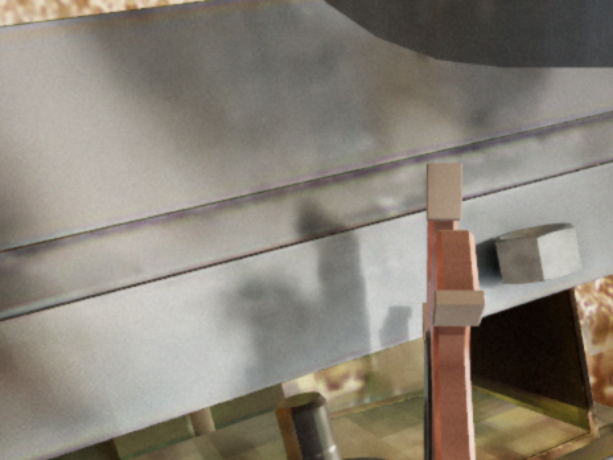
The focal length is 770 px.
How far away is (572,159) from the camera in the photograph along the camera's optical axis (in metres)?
0.356

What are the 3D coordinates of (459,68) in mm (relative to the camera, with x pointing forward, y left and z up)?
(329, -65, 67)

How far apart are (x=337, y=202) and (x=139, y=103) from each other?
0.275 ft

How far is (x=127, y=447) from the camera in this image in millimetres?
913

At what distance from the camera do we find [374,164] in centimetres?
31.7

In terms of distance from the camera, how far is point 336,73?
1.027 ft

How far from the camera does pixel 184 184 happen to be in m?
0.295

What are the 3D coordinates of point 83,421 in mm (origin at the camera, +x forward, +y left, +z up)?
(283, 79, -69)

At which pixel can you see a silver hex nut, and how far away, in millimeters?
(523, 262), 308 millimeters

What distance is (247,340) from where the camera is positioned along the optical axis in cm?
30.1

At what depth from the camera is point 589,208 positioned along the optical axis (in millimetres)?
349

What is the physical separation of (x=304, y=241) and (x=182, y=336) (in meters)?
0.060

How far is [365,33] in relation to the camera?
0.317 meters
